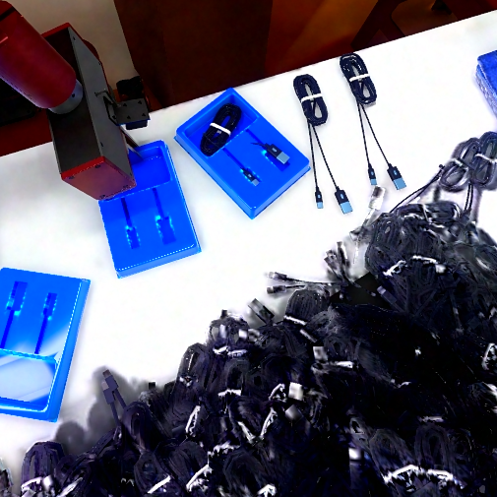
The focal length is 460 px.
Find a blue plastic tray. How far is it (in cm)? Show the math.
Location: (142, 238)
Edge pixels: (103, 220), (183, 194)
Apparent size = sqrt((183 - 103)^2 + (220 - 194)^2) = 84 px
Real size: about 9.7 cm
Depth = focal length * real size / apparent size = 460 * 9.7 / 84 = 53.1 cm
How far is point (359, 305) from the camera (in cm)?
48.7
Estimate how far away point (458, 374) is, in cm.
43.6
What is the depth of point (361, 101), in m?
0.592
